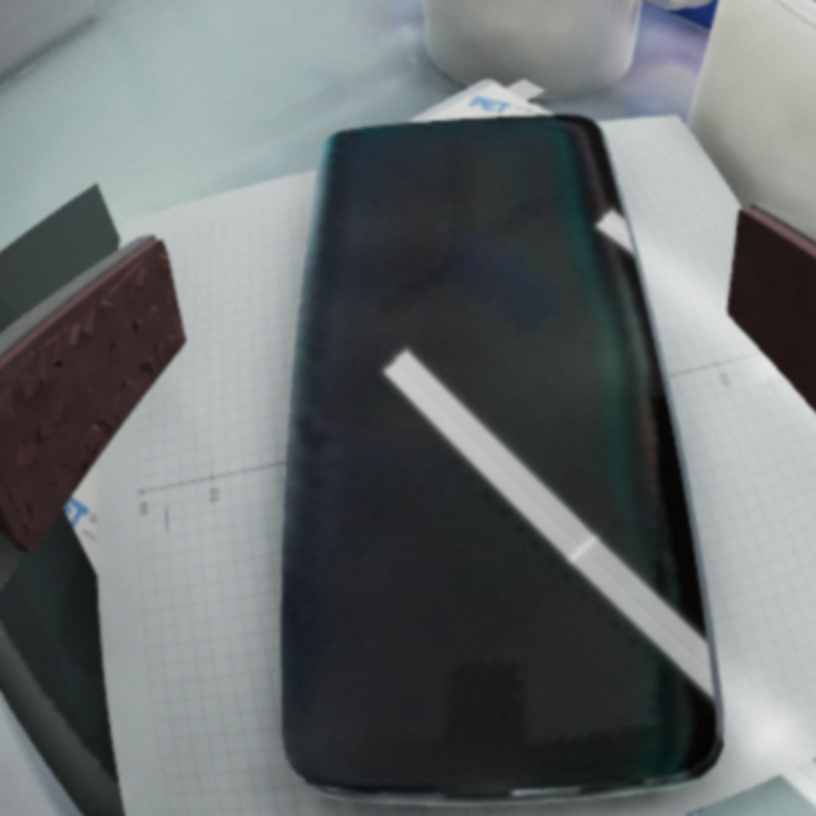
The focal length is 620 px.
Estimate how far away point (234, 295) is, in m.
0.151
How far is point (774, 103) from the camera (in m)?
0.148
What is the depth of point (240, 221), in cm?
16.3
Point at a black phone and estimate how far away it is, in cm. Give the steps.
Pixel: (481, 508)
Edge pixels: (286, 470), (684, 452)
Apparent size = √((684 - 286)² + (470 - 452)²) = 398 px
Actual size ≈ 7.3 cm
Depth = focal length × actual size / apparent size = 620 × 7.3 / 398 = 11.4 cm
